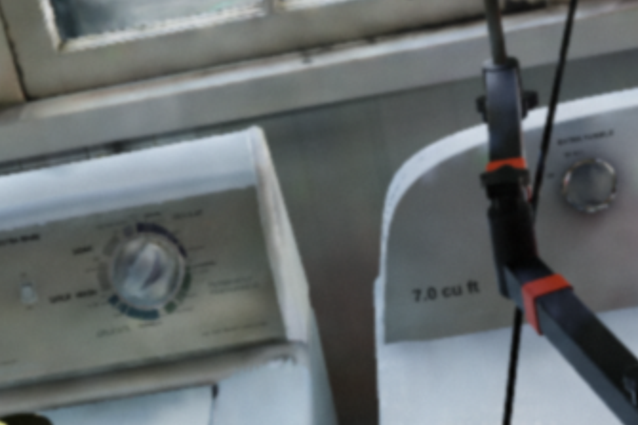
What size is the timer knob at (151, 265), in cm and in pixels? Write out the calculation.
Physical size ~ 6.5 cm
Edges: (122, 295), (169, 247)
Size in pixels = sqrt((169 - 122)**2 + (295 - 247)**2) = 67 px
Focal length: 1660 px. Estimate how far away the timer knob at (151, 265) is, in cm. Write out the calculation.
Distance = focal length * physical size / size in pixels = 1660 * 6.5 / 67 = 161.0 cm
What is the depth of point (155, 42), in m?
1.820
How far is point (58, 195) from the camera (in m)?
1.645
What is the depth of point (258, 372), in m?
1.590
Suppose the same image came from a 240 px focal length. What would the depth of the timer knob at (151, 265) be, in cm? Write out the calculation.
Distance = focal length * physical size / size in pixels = 240 * 6.5 / 67 = 23.3 cm
